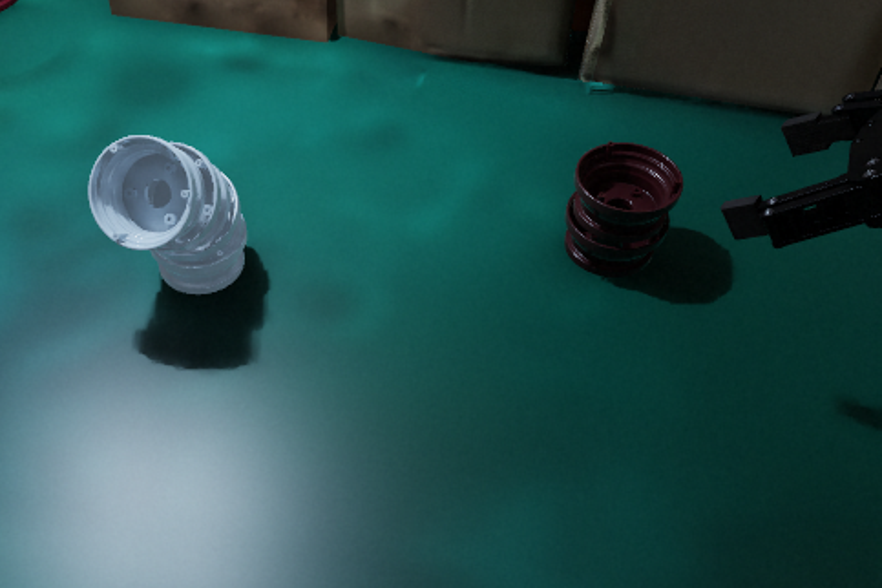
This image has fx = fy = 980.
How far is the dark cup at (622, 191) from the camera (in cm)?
55.2
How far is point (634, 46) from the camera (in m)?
0.663
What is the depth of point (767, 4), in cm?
61.7
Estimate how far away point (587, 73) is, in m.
0.681
